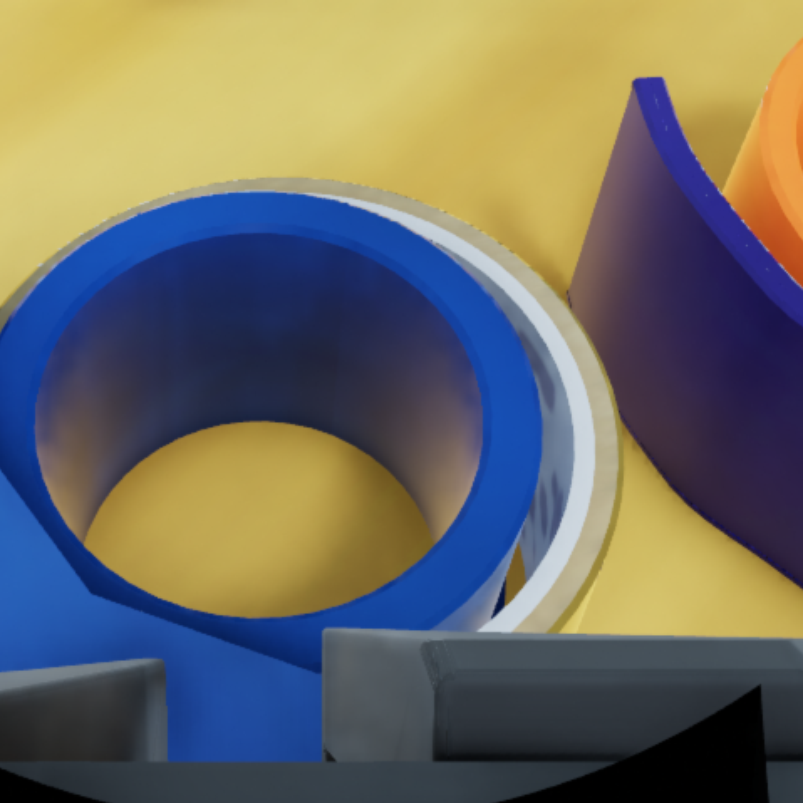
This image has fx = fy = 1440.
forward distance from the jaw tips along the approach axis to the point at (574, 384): 6.7 cm
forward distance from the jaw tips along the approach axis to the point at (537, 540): 8.4 cm
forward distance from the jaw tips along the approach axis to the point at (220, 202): 8.0 cm
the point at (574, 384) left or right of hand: Right
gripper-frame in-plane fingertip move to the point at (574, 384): Right: 4.2 cm; up: 1.7 cm
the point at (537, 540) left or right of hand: Right
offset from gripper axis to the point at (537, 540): Right: 4.1 cm; down: 1.1 cm
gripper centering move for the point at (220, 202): Left: 0.6 cm; up: 4.1 cm
